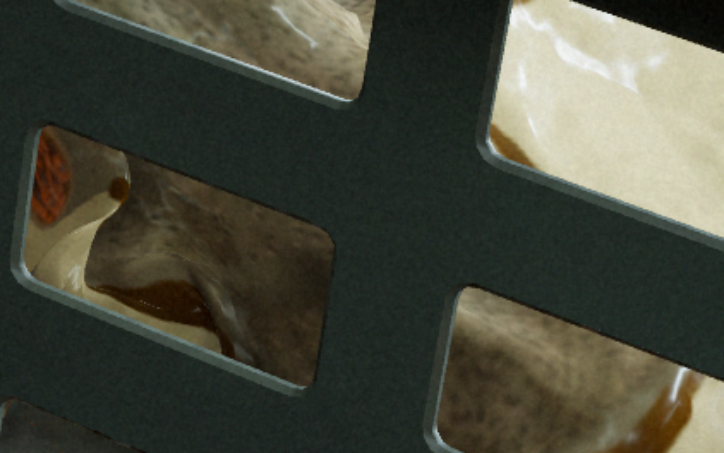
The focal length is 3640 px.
Determine the distance from pixel (79, 88) to pixel (663, 172). Measure in centimetres. Answer in JSON.
Answer: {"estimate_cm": 10.6}
Does pixel (705, 35) or pixel (536, 119) sit farther from the camera? Answer in JSON.
Answer: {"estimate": "pixel (536, 119)"}
Which is the closer of the two, pixel (663, 172) or pixel (417, 270)? Answer in JSON.
Answer: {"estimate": "pixel (417, 270)"}
Between pixel (417, 270) and pixel (705, 35), what's the distance? Measure in centimetres. Answer in JSON.
Answer: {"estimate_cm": 2.9}
Which is more close to camera, pixel (79, 88) or pixel (343, 28)? Answer in JSON.
Answer: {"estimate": "pixel (79, 88)"}
